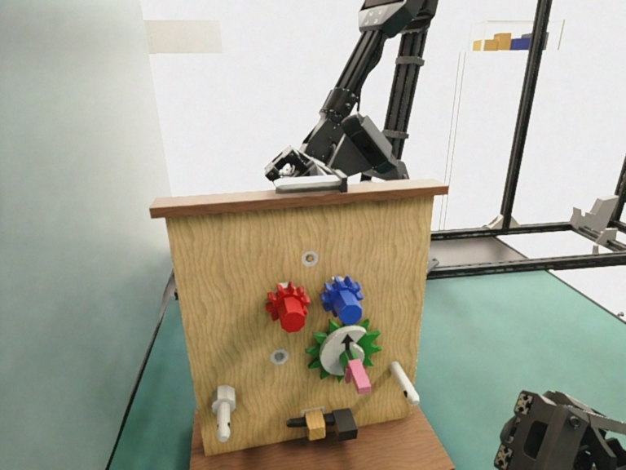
range to the red pinion at pixel [294, 318] (centimeters) ... 27.4
depth at the star wheel at pixel [338, 348] (centimeters) ... 33.1
the blue pinion at pixel [344, 299] / the red pinion at pixel [294, 318] distance (centimeters) ... 4.0
